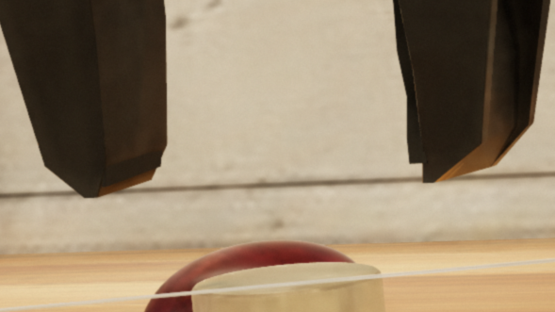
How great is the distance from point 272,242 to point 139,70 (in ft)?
0.437

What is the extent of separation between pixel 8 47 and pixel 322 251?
0.484 feet

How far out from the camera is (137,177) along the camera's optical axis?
0.440 metres

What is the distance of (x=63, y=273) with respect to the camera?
661mm

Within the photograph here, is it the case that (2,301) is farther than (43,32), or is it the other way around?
(2,301)

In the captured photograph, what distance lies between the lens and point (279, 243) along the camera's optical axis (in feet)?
1.852

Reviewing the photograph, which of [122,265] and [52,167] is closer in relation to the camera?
[52,167]

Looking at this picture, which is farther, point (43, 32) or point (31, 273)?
point (31, 273)

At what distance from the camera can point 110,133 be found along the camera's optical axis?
0.429 m

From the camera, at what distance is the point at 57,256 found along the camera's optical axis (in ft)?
2.269

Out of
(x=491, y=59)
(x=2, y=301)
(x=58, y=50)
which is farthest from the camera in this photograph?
(x=2, y=301)

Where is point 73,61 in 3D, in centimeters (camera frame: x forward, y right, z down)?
(42.6, -3.1, -1.4)

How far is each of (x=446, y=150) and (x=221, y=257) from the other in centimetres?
16.5

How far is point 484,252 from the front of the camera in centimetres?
63.2

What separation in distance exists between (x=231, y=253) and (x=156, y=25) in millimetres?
126

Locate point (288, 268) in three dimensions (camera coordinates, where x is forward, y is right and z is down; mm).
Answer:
(431, 2, 17)

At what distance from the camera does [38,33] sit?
0.428m

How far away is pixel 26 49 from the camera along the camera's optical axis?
1.408 feet

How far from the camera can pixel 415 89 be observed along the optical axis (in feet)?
1.316

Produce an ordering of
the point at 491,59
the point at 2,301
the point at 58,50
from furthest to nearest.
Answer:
the point at 2,301
the point at 58,50
the point at 491,59

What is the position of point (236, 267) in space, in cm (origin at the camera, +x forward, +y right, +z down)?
(55.6, -0.8, 2.2)

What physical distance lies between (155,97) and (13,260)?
257 millimetres
